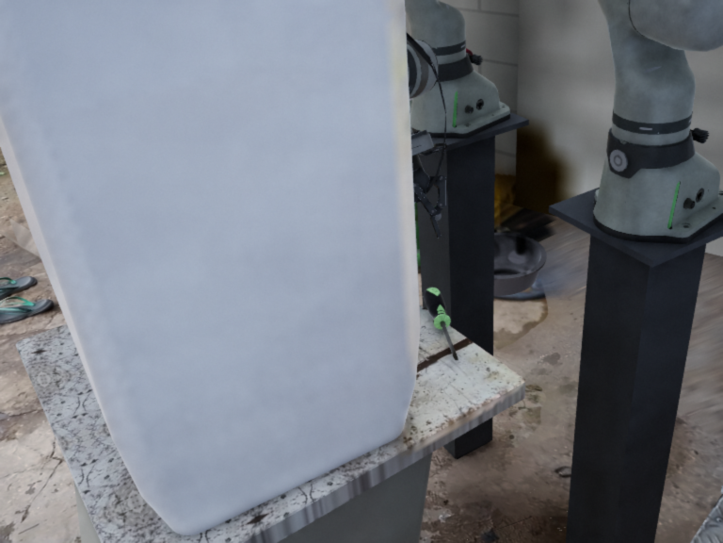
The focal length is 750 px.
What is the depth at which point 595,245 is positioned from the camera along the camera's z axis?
129.0cm

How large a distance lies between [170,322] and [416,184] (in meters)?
0.64

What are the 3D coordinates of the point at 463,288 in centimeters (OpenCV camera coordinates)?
(24.7, 4.2, 182.1)

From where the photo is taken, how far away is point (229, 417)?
88.5 cm

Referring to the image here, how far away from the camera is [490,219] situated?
1.76 meters

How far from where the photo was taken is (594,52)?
2837 mm

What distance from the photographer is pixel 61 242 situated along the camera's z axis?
2.301 ft

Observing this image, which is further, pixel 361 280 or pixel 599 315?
pixel 599 315

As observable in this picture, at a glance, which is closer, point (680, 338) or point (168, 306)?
point (168, 306)

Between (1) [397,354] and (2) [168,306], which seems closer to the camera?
(2) [168,306]

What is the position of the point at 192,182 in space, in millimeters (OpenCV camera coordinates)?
(-165, -87, 733)

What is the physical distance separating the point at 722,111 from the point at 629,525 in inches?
65.38

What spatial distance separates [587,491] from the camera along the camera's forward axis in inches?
61.36

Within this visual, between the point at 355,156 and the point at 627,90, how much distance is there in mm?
485

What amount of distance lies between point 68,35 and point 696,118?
252.6cm

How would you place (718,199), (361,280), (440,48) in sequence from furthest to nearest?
(440,48)
(718,199)
(361,280)

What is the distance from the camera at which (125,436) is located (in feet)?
2.73

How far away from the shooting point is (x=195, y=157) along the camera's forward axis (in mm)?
723

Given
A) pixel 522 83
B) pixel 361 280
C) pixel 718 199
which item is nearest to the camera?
pixel 361 280

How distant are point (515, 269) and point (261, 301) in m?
2.27

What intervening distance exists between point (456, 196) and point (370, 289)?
822 mm

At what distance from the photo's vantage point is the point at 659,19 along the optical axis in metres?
0.97

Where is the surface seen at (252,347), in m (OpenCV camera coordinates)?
(-0.124, 0.086, 0.857)
